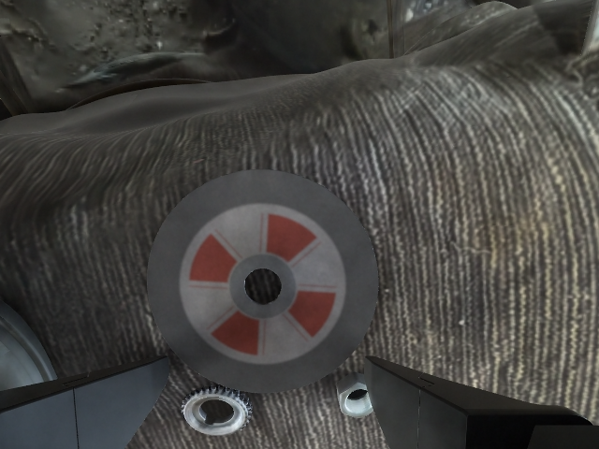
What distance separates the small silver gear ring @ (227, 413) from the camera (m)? Approximately 0.155 metres.
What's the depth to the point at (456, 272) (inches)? It's roughly 5.4 inches from the lens.
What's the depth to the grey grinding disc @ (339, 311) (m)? I'd estimate 0.135 metres.
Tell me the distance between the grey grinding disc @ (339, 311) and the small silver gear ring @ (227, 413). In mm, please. About 80 millimetres.
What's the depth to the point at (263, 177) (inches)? Somewhere near 5.0 inches.
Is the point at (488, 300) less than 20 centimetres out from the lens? yes
